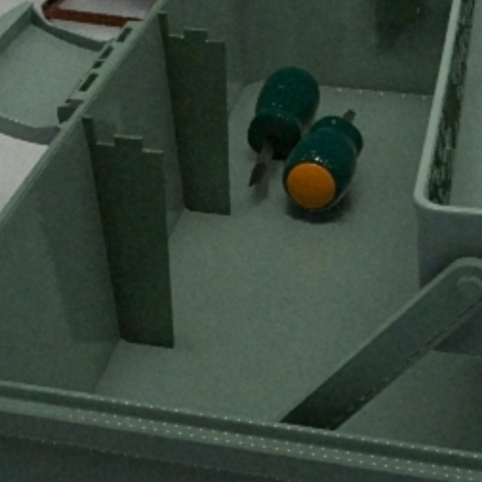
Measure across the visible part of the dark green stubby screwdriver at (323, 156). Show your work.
Actual size ≈ 3.0 cm
Endpoints: (301, 139), (352, 178)
Apparent size = √((352 - 301)² + (178 - 139)²) = 64 px
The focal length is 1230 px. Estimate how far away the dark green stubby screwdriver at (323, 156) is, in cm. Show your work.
Depth = focal length · actual size / apparent size = 1230 · 3.0 / 64 = 57.7 cm
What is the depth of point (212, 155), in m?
0.581
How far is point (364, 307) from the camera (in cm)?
52.6
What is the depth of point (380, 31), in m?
0.697
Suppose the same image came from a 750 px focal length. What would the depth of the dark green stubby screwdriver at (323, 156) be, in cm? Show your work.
Depth = focal length · actual size / apparent size = 750 · 3.0 / 64 = 35.2 cm
